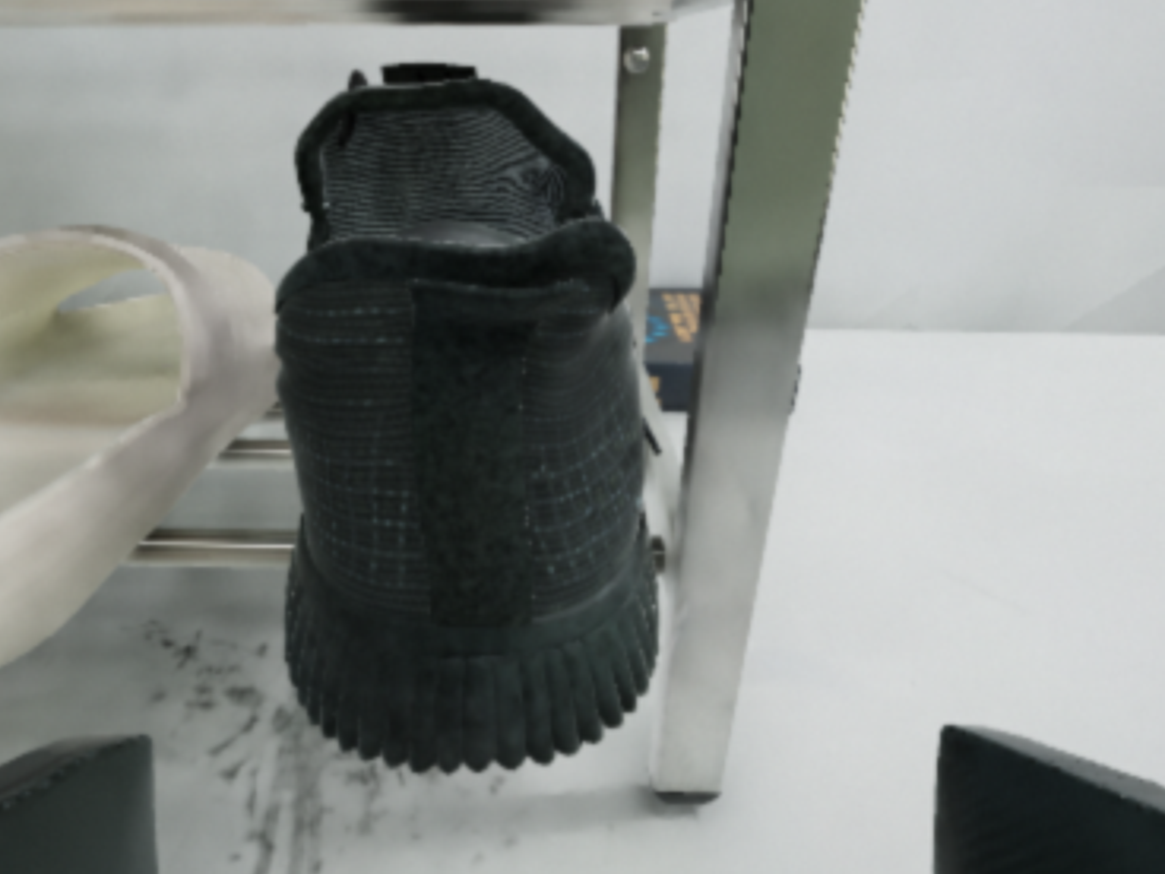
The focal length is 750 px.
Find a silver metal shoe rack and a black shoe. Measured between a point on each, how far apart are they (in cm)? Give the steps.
Silver metal shoe rack: pixel (780, 166), depth ≈ 13.5 cm
Black shoe: pixel (501, 527), depth ≈ 13.1 cm
Gap across the image ≈ 8.2 cm
Depth gap = 13.5 − 13.1 = 0.4 cm
Total distance = √(gap across the image² + depth gap²) = √(8.2² + 0.4²) = 8.2 cm
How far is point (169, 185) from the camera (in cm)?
59.3
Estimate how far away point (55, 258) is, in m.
0.248
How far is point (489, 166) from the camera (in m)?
0.198
